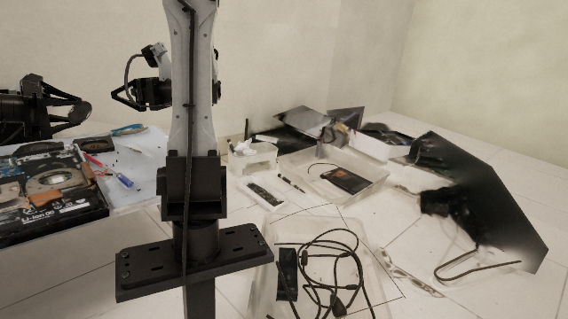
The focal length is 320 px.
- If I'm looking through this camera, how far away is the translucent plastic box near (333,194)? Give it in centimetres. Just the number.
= 120.7
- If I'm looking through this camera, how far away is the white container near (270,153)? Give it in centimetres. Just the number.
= 129.8
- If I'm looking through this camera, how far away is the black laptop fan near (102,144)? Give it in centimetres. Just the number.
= 80.4
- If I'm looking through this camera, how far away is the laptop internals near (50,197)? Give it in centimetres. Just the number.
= 52.1
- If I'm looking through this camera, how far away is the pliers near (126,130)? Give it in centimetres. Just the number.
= 87.5
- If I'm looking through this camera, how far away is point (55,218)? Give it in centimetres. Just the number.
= 50.7
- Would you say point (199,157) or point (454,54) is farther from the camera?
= point (454,54)
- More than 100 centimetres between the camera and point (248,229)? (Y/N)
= N
